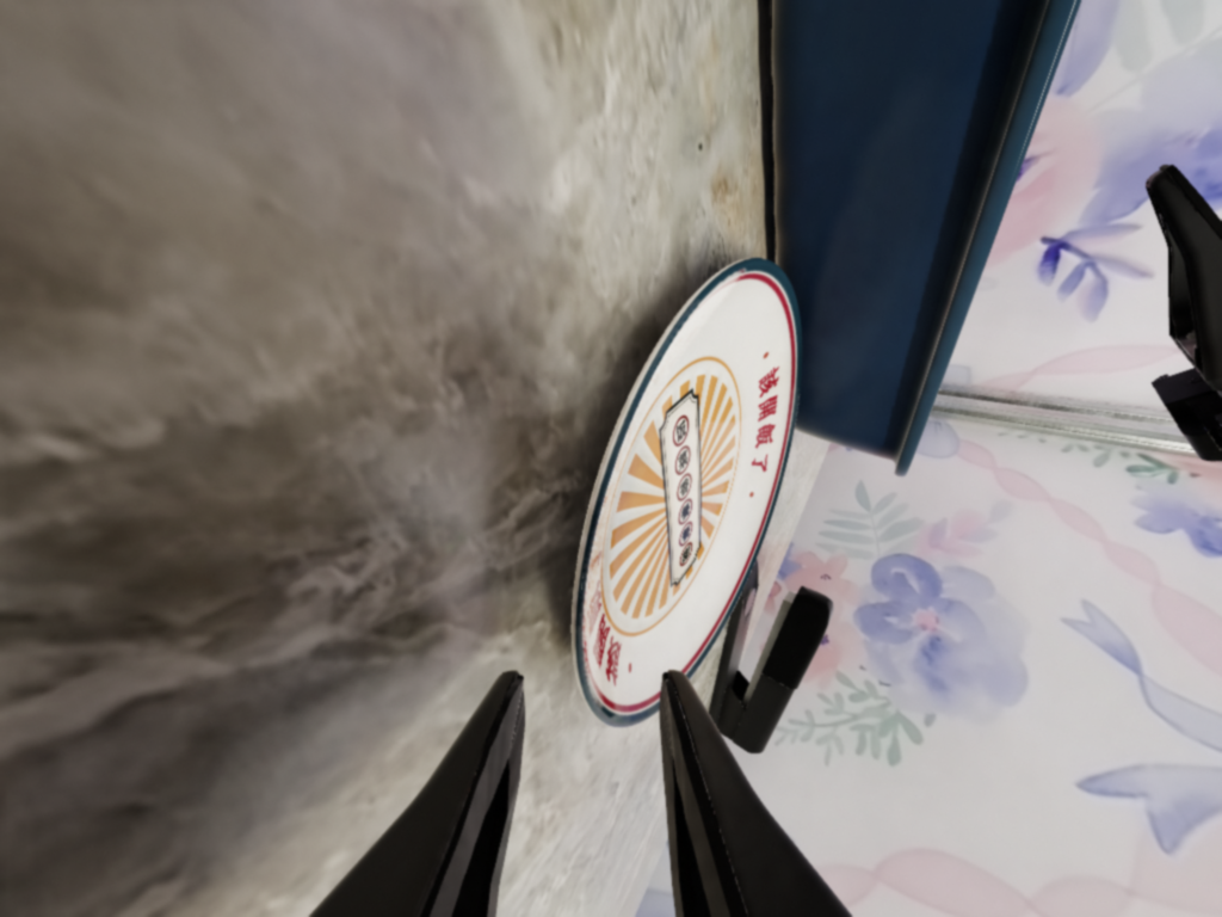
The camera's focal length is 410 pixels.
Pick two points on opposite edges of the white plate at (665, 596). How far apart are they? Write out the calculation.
True span ≈ 16.1 cm
Opposite edges: (608, 725), (763, 258)
Span in the image = √((763 − 608)² + (725 − 258)²) = 492 px
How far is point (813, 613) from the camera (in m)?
0.276
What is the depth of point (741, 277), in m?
0.129
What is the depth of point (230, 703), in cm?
6.4
